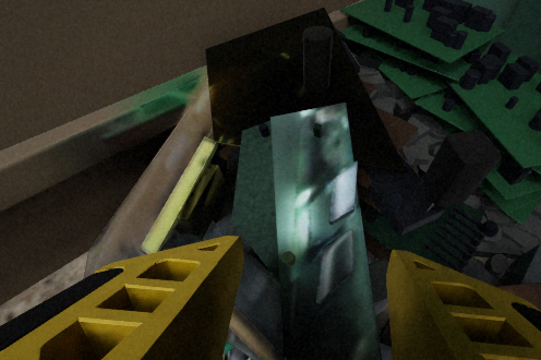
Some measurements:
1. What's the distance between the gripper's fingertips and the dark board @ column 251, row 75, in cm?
About 16.5 cm
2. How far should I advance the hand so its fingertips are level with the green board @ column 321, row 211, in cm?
About 5.1 cm
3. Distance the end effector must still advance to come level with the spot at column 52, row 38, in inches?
About 4.7 in
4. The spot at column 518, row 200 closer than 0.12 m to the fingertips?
No
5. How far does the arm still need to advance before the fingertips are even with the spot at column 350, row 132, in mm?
About 106 mm
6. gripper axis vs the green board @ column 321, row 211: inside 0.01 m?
No
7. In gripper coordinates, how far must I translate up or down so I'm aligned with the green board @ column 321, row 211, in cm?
2.2 cm down
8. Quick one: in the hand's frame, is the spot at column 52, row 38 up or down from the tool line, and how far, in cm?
6.0 cm up
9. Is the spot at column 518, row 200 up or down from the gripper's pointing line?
Down
